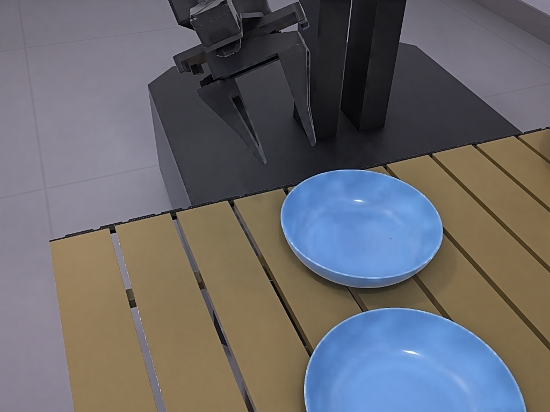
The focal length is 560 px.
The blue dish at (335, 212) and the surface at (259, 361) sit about 6.7 inches from each other.
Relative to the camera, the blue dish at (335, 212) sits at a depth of 20.1 inches.
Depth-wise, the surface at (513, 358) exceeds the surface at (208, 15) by 2.7 inches.
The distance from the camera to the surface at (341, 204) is 20.3 inches.
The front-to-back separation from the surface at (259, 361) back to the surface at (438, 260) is 3.1 inches.
